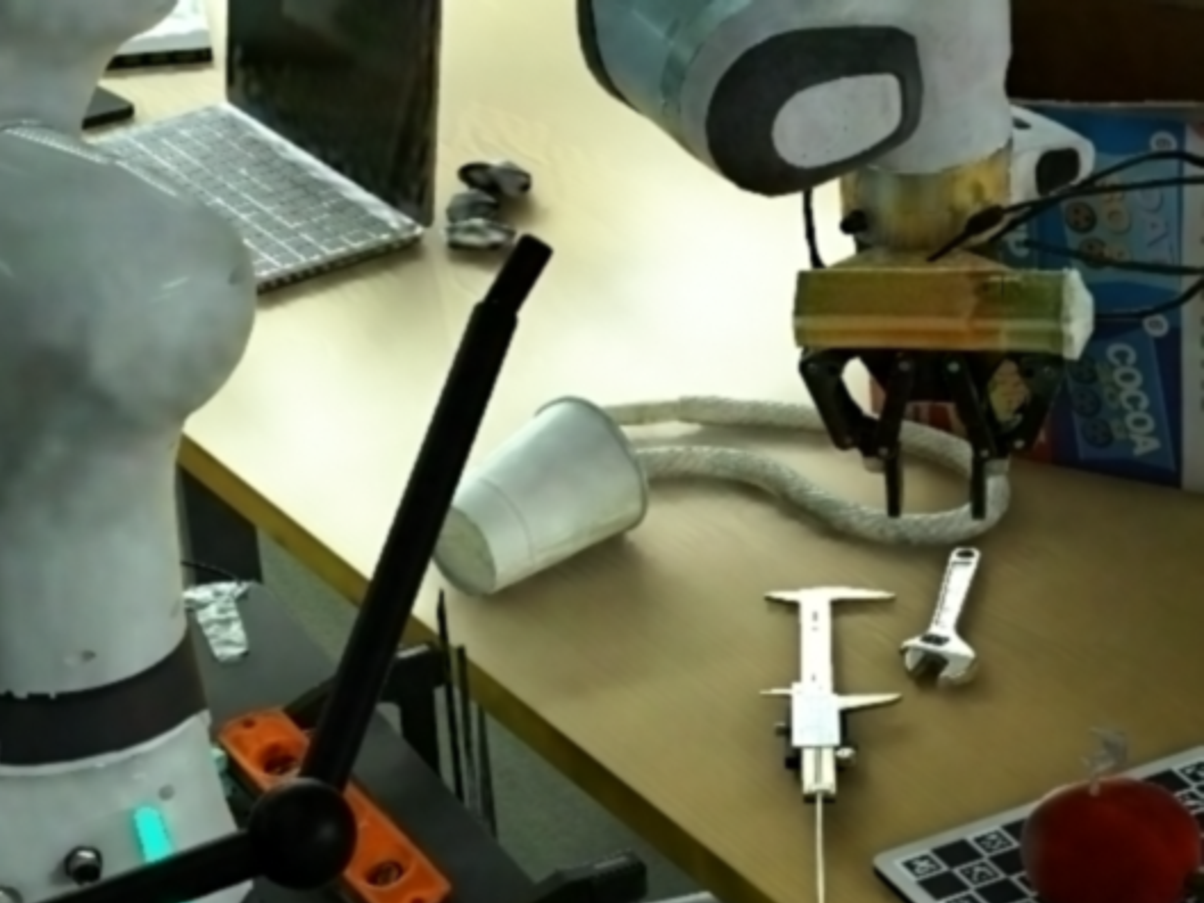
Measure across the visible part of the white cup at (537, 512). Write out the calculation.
Physical size ≈ 7.6 cm
Endpoints: (505, 441), (559, 561)
Size in the image = √((559 − 505)² + (561 − 441)²) = 132 px
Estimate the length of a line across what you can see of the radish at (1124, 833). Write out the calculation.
Physical size ≈ 7.9 cm
Endpoints: (1044, 902), (1172, 793)
Size in the image = √((1172 − 1044)² + (902 − 793)²) = 168 px
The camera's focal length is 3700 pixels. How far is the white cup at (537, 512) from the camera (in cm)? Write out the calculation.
Distance from the camera = focal length × physical size ÷ size in the image = 3700 × 7.6 ÷ 132 = 213.0 cm
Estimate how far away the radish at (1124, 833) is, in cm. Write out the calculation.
Distance from the camera = focal length × physical size ÷ size in the image = 3700 × 7.9 ÷ 168 = 174.0 cm
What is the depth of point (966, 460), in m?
2.15
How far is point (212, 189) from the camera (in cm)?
263.0
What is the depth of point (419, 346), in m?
2.40
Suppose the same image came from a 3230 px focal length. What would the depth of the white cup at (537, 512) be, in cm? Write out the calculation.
Distance from the camera = focal length × physical size ÷ size in the image = 3230 × 7.6 ÷ 132 = 186.0 cm
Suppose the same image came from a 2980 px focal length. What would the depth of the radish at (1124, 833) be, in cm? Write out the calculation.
Distance from the camera = focal length × physical size ÷ size in the image = 2980 × 7.9 ÷ 168 = 140.1 cm
